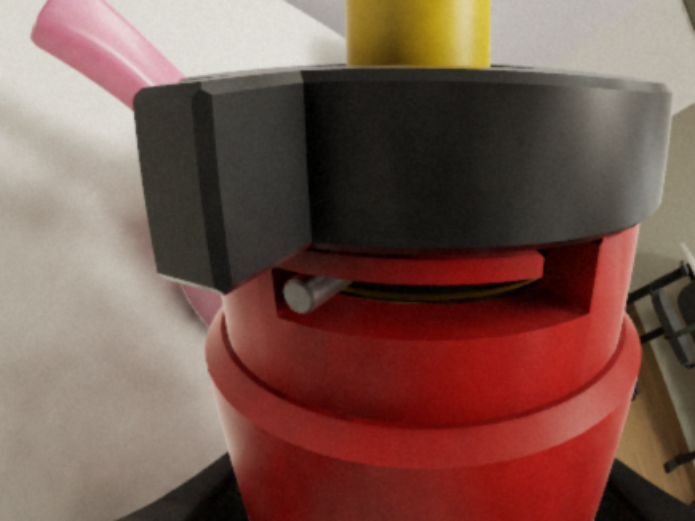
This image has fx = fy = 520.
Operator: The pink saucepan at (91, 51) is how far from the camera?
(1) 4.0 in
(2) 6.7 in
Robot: (1)
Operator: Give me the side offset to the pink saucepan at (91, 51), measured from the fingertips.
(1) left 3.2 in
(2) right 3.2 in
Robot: (1)
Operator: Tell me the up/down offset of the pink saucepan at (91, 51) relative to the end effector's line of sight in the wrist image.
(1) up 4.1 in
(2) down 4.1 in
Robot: (1)
